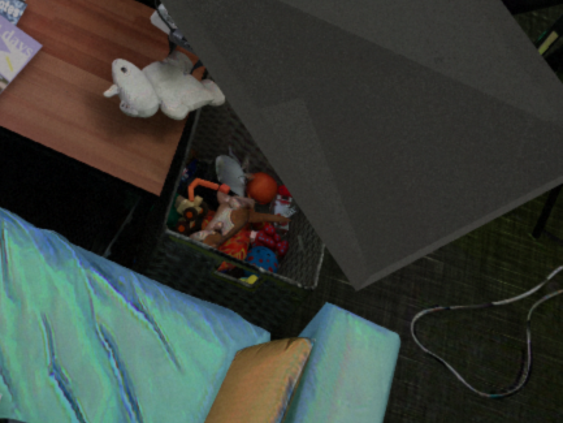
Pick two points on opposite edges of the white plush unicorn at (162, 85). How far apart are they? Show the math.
True span ≈ 11.6 cm
Edges: (159, 61), (167, 115)
Apparent span = √((167 - 159)² + (115 - 61)²) = 55 px
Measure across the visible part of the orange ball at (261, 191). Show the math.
True span ≈ 7.6 cm
Edges: (261, 172), (261, 204)
Apparent span = 204 - 172 = 32 px
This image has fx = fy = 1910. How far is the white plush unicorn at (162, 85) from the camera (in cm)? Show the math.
Distance = focal length · true span / apparent span = 1910 · 11.6 / 55 = 402.8 cm
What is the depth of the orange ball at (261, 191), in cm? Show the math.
Distance = focal length · true span / apparent span = 1910 · 7.6 / 32 = 453.6 cm
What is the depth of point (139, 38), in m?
4.19
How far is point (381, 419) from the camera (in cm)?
367.1
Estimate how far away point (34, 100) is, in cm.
401.1
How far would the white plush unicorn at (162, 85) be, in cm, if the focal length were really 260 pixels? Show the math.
Distance = focal length · true span / apparent span = 260 · 11.6 / 55 = 54.8 cm
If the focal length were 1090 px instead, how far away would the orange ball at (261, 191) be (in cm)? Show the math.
Distance = focal length · true span / apparent span = 1090 · 7.6 / 32 = 258.9 cm
